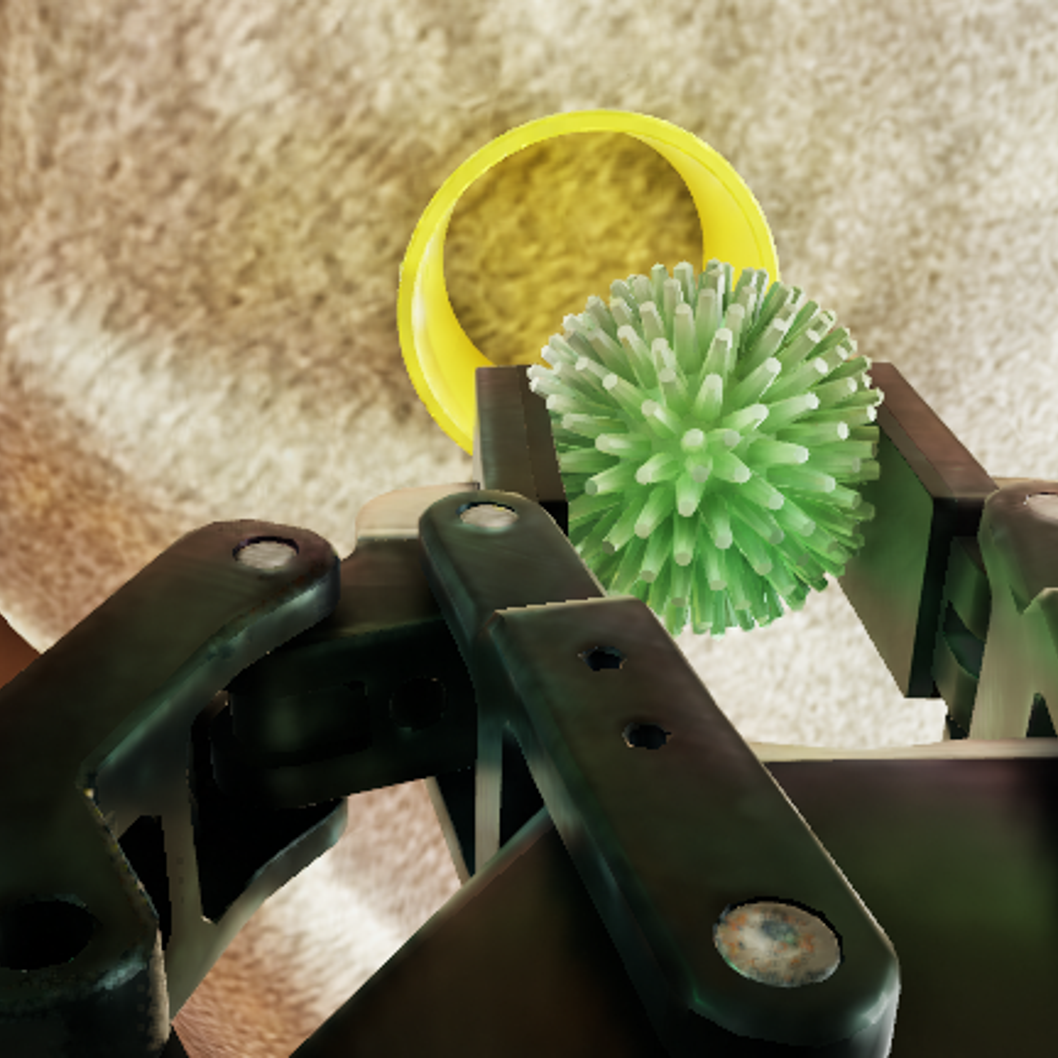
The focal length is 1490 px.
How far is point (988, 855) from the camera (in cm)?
8.8
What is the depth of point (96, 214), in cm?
24.8
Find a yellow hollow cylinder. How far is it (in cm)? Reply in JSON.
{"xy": [434, 353], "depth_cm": 24.4}
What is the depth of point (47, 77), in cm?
23.8
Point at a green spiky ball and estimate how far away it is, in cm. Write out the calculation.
Position in the image: (650, 390)
Edge pixels: (676, 264), (765, 629)
Apparent size = sqrt((765 - 676)^2 + (629 - 264)^2) = 376 px
Physical size ≈ 3.8 cm
Distance from the camera = focal length * physical size / apparent size = 1490 * 3.8 / 376 = 15.1 cm
